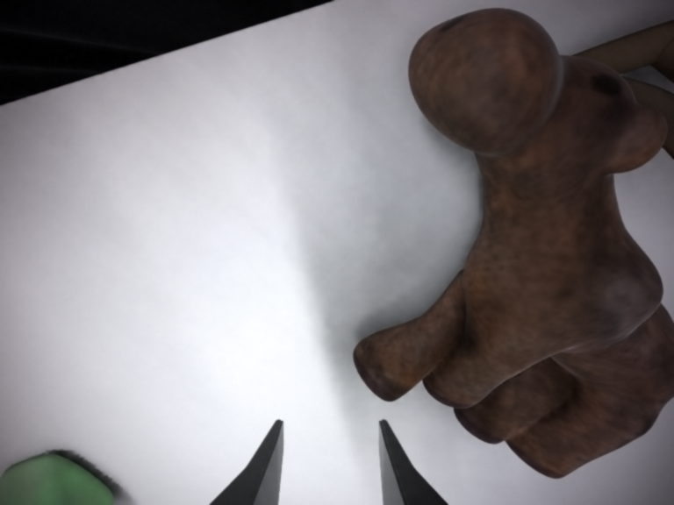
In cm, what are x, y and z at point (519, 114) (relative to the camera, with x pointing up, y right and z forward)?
(3.3, 4.4, 8.4)

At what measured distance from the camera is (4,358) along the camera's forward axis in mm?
230

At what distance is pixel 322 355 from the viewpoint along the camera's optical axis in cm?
21.5

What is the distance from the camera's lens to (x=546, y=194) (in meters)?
0.113

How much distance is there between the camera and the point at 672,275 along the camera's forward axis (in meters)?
0.180

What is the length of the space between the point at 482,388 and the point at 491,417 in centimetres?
4.7

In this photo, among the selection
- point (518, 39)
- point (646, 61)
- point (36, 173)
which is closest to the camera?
point (518, 39)

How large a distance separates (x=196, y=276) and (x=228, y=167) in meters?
0.067

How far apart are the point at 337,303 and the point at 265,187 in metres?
0.076

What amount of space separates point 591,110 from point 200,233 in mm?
169

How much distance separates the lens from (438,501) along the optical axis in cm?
9.4

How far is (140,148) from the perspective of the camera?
16.5 cm

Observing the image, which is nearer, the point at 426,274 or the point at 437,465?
the point at 426,274

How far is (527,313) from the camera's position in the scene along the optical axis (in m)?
0.128

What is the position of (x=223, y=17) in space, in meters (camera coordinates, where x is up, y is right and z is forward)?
(0.235, -0.114, 0.348)

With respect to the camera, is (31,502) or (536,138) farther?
(31,502)

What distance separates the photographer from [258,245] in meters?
0.184
